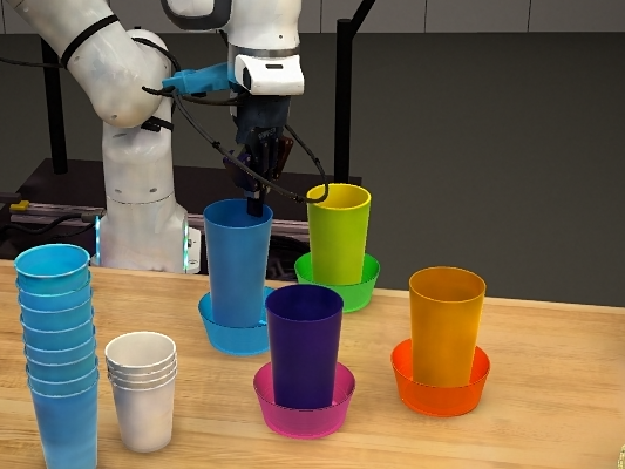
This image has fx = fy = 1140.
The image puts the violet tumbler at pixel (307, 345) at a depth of 4.1 ft.
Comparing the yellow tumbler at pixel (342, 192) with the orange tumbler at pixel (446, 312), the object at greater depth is the yellow tumbler.
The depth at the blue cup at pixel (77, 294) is 3.7 ft.
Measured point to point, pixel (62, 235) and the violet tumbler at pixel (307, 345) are 2.8 ft apart.
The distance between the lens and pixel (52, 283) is 3.7 ft.
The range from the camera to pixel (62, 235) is 6.5 ft.
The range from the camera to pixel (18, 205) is 6.7 ft.
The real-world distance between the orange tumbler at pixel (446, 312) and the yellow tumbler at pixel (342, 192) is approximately 1.2 ft.
